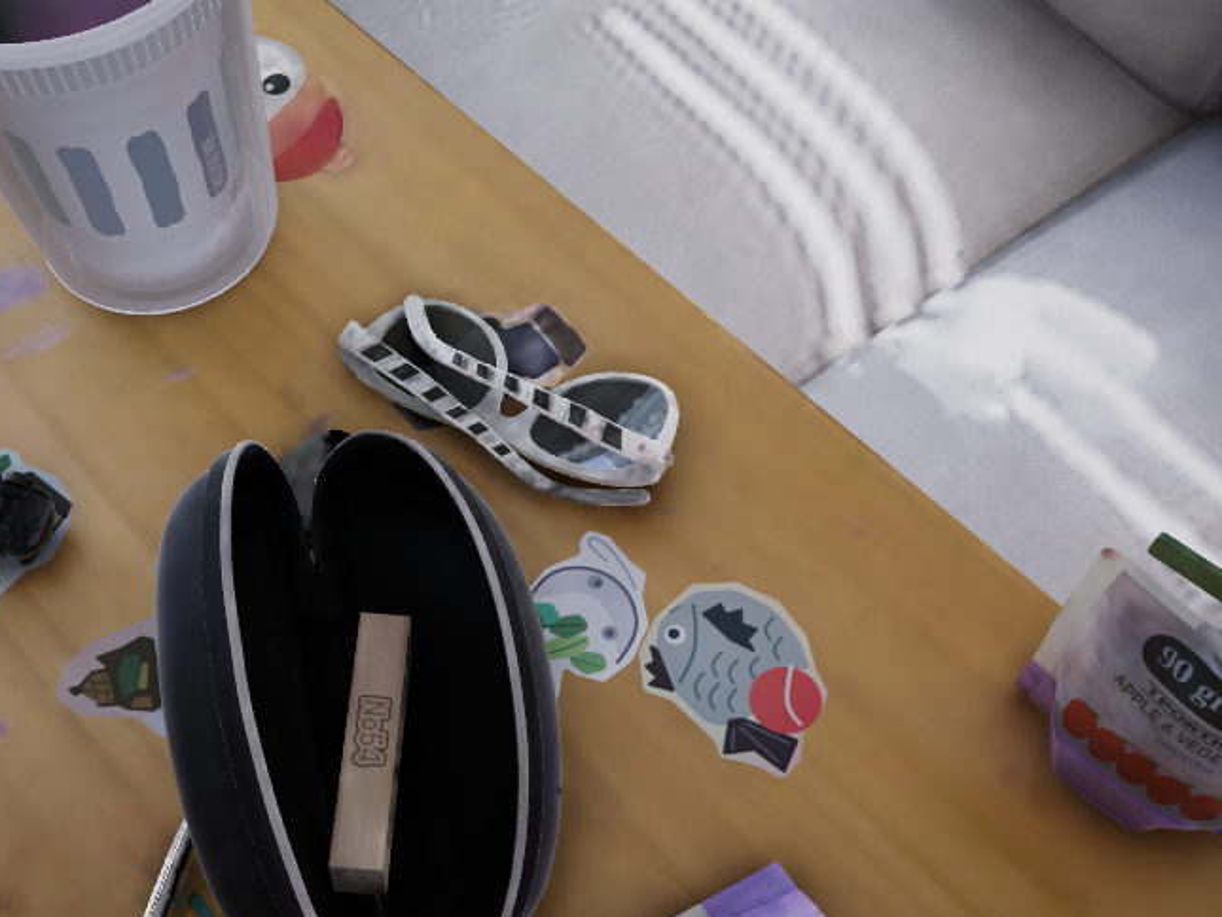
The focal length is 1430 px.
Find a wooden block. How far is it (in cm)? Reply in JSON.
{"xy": [349, 859], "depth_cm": 37.9}
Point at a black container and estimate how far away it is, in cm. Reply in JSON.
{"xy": [485, 709], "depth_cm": 41.7}
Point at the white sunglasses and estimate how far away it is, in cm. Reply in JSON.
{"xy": [620, 413], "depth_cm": 46.5}
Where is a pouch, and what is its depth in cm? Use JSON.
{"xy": [1122, 749], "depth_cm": 38.3}
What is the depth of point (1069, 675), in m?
0.389
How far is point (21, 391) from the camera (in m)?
0.494
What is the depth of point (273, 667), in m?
0.428
